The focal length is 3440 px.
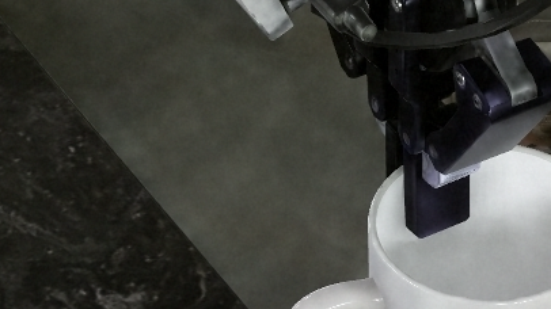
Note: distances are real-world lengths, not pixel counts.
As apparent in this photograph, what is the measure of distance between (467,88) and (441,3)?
0.028 meters

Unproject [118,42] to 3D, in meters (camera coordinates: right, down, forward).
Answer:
(-0.073, -0.052, 1.612)

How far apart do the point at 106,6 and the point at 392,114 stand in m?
0.527

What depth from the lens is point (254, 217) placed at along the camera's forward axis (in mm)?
1504

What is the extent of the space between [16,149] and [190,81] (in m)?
0.283

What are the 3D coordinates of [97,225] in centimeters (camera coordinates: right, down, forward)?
(-6.6, 2.6, 127.2)

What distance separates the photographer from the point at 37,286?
124.5 centimetres

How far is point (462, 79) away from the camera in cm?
105.7

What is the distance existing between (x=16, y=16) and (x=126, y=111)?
0.094 meters

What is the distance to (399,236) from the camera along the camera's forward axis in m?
1.147

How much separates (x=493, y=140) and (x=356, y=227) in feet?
1.391

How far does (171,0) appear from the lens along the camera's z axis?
163.7cm

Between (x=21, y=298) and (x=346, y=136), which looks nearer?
(x=21, y=298)

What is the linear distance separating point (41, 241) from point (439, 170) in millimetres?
219

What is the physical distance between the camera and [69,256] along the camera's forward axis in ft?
4.127

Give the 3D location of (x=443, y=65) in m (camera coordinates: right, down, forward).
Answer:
(0.053, -0.028, 1.082)

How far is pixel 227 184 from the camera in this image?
4.998 feet

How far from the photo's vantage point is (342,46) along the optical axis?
3.730 ft

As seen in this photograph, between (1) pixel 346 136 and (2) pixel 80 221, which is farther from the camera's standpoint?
(1) pixel 346 136

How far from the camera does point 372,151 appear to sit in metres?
1.539
